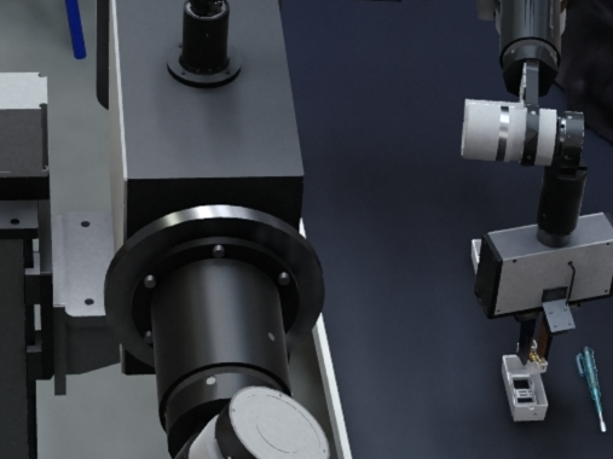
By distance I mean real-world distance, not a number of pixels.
pixel [497, 10]–pixel [177, 180] distance	0.65 metres
depth reading for pixel [194, 160]	2.20 metres
camera depth of pixel [594, 143]	2.96 metres
pixel [177, 180] z distance from camera	2.18 metres
estimated depth of pixel [388, 38]	3.10 metres
